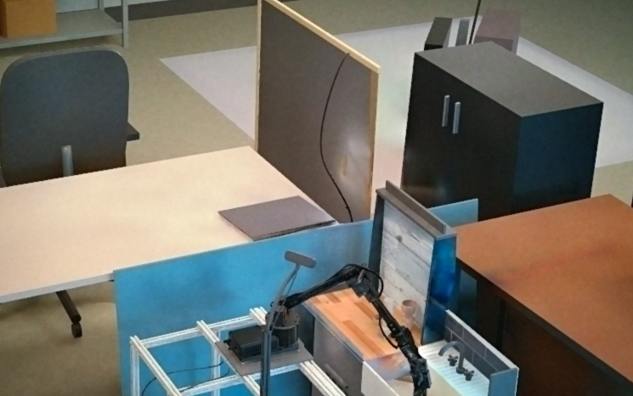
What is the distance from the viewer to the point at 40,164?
482.4cm

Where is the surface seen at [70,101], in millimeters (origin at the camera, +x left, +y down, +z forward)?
(845, -332, 4741)

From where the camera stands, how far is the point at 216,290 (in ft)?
13.998

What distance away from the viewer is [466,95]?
4883 millimetres

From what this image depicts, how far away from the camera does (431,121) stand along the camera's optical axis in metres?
5.126

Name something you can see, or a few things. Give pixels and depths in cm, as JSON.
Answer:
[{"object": "wooden cup", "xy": [405, 305], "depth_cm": 419.6}, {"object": "laptop", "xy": [295, 218], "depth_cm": 446.2}]

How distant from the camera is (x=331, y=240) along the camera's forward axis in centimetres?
442.0

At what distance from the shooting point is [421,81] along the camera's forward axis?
5136 mm

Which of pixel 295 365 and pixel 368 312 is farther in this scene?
pixel 368 312

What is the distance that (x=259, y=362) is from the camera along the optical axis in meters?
3.883

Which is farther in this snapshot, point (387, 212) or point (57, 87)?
point (57, 87)

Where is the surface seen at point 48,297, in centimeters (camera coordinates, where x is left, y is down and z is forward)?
(104.3, 38.6, 536.5)

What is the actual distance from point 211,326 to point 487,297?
1.289 m

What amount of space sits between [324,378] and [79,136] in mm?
1500

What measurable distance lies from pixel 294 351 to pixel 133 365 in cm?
47.9

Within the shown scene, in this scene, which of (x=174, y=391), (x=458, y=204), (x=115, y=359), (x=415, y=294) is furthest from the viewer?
(x=115, y=359)

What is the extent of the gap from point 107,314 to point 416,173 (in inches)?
51.22

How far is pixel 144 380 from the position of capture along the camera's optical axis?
4.237 metres
